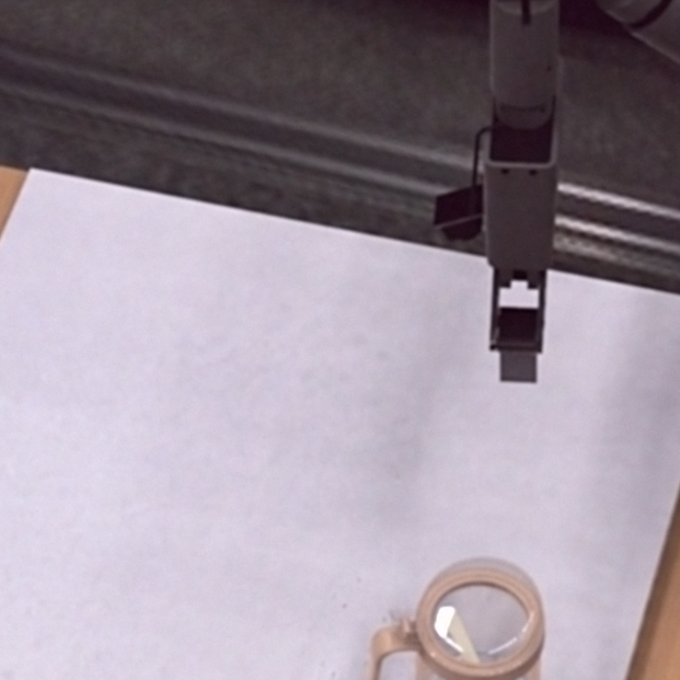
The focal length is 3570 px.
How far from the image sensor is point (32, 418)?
95.61 inches

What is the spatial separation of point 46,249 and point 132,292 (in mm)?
73

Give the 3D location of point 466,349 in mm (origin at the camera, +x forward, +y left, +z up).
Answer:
(2463, -87, -6)

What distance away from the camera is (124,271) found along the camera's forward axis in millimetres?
2506

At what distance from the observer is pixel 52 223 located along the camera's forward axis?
253.4cm

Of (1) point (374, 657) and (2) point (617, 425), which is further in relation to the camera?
(2) point (617, 425)

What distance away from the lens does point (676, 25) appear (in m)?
2.119

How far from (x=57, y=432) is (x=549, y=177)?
460 millimetres

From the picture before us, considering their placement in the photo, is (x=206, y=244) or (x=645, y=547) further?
(x=206, y=244)

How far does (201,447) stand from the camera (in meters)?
2.413

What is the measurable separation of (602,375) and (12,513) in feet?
1.360

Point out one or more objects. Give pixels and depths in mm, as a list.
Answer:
- clear jar (460, 654): 2183 mm

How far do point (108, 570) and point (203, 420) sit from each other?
137mm

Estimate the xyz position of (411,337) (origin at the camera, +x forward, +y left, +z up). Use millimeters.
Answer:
(2470, -50, 2)

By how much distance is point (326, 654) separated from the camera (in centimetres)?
231.1

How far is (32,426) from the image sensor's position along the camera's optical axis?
7.954ft

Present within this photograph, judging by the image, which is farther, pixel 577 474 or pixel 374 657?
pixel 577 474

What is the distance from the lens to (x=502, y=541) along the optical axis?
2.365 meters
